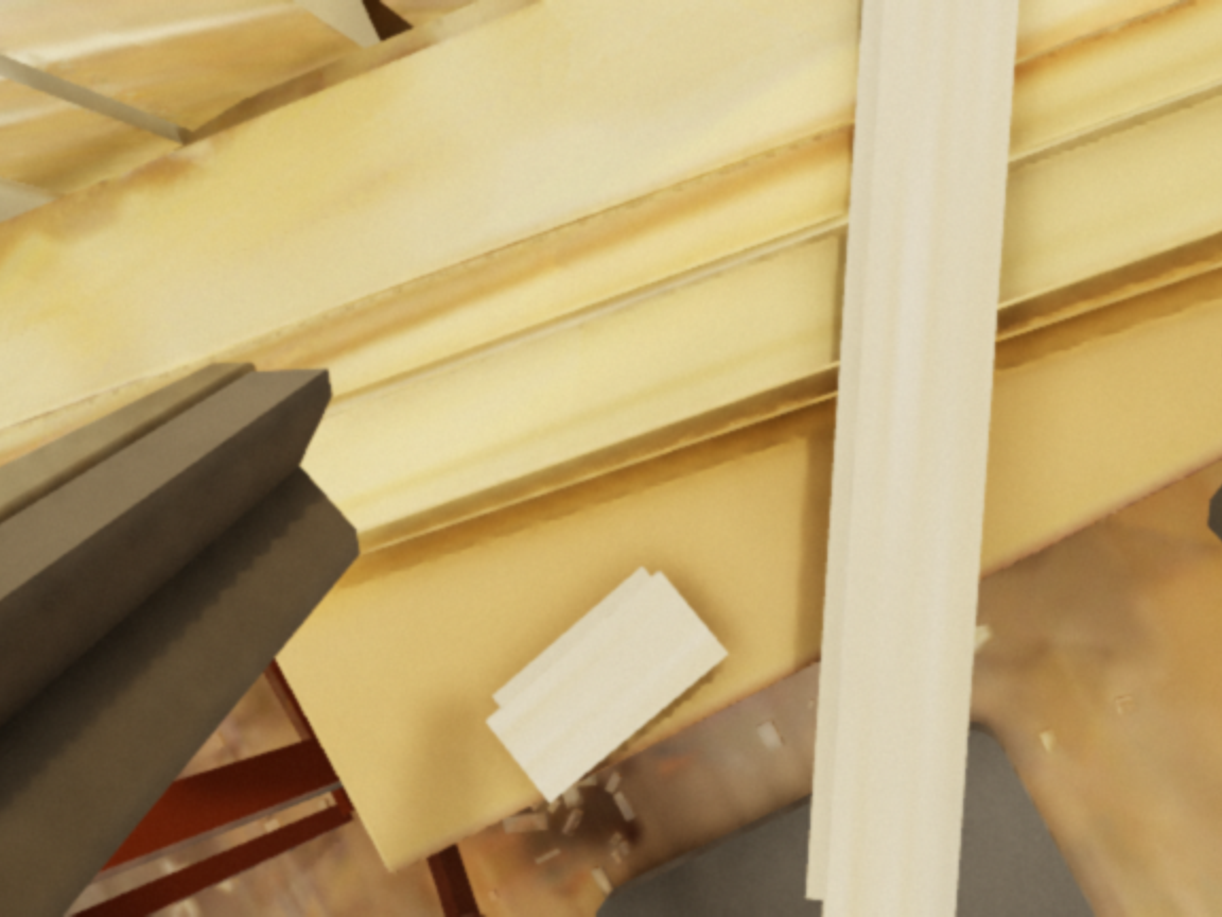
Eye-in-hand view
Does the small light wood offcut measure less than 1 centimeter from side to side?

no

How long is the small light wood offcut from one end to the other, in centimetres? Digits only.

5

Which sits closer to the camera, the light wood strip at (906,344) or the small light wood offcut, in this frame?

light wood strip

